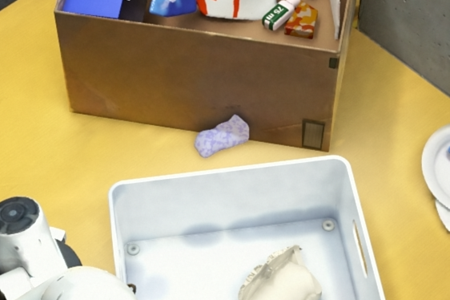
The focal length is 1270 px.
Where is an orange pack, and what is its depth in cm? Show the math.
Pixel: (305, 22)
Edges: (290, 17), (316, 23)
Size in the image = sqrt((316 - 290)^2 + (23 - 17)^2) = 27 px
Real size ≈ 4.7 cm
Distance = focal length * real size / size in the image = 1270 * 4.7 / 27 = 221.1 cm
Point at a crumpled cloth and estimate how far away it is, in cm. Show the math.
Pixel: (228, 135)
Edges: (197, 150), (247, 124)
Size in the image = sqrt((247 - 197)^2 + (150 - 124)^2) = 56 px
Real size ≈ 10.1 cm
Distance = focal length * real size / size in the image = 1270 * 10.1 / 56 = 229.1 cm
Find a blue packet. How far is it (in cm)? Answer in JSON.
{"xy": [166, 0], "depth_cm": 216.5}
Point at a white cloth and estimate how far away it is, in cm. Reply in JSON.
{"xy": [286, 286], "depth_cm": 196.2}
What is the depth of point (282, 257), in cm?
200.1
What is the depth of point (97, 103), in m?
2.227
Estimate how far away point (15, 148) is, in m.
2.221
